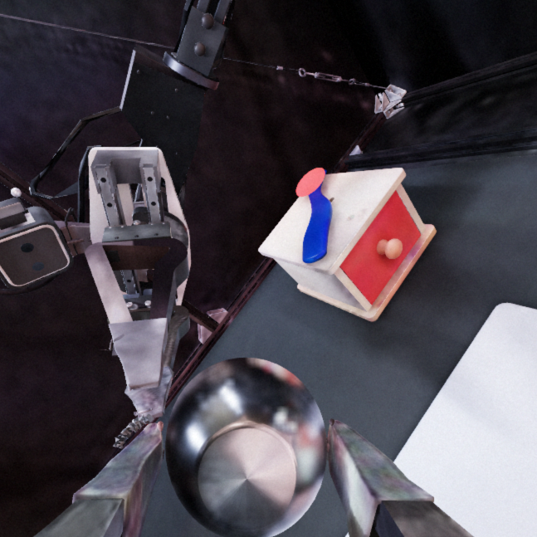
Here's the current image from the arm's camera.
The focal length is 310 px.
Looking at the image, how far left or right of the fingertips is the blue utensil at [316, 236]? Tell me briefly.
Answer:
From here, 85 mm to the right.
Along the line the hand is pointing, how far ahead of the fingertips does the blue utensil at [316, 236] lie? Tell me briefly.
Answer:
About 263 mm.
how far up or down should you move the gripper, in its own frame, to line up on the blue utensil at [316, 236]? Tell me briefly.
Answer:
Shift 38 mm down.
